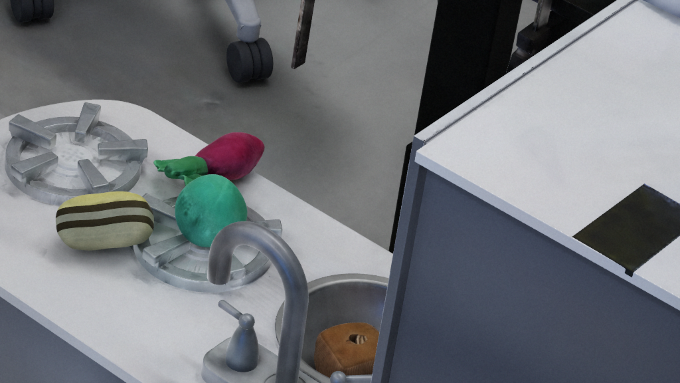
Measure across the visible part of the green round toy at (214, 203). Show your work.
Physical size ≈ 6.4 cm
Edge pixels: (179, 229), (237, 188)
Size in pixels = √((237 − 179)² + (229 − 188)²) = 71 px
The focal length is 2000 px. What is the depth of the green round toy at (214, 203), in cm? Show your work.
Distance = focal length × physical size / size in pixels = 2000 × 6.4 / 71 = 180.3 cm
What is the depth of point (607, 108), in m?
1.45
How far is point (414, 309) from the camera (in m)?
1.48
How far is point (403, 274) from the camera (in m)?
1.46
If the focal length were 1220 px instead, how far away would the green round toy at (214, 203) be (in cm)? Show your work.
Distance = focal length × physical size / size in pixels = 1220 × 6.4 / 71 = 110.0 cm
